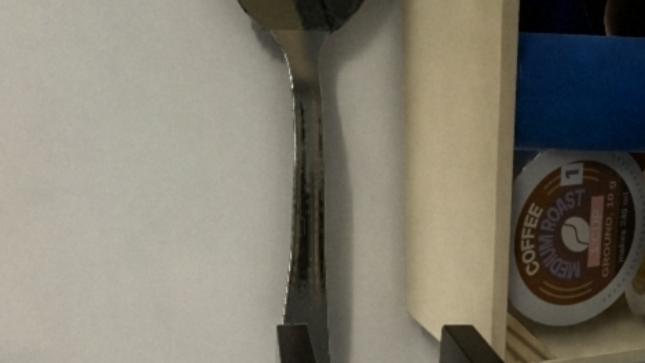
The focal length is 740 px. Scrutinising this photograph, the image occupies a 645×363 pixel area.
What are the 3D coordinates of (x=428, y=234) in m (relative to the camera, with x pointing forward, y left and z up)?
(0.216, -0.031, -0.016)

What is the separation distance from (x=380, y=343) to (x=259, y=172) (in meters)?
0.069

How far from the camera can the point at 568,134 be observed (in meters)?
0.184

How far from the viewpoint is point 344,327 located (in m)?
0.230

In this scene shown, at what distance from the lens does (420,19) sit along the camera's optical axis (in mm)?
212

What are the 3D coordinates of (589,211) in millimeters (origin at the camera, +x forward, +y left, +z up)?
(197, -69, -8)

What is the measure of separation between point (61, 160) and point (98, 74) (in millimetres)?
25

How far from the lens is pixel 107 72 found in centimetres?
19.9

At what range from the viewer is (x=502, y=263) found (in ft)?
0.588

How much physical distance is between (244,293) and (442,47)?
89 mm

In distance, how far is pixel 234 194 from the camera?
213 millimetres

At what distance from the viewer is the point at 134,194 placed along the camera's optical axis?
0.203m

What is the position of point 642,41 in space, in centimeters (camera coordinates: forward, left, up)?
(18.9, -7.7, 3.3)

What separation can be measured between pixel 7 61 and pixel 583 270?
0.528ft

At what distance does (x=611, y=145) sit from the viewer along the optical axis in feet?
0.621

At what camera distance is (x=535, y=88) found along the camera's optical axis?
0.177 metres

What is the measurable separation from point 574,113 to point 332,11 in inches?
2.84
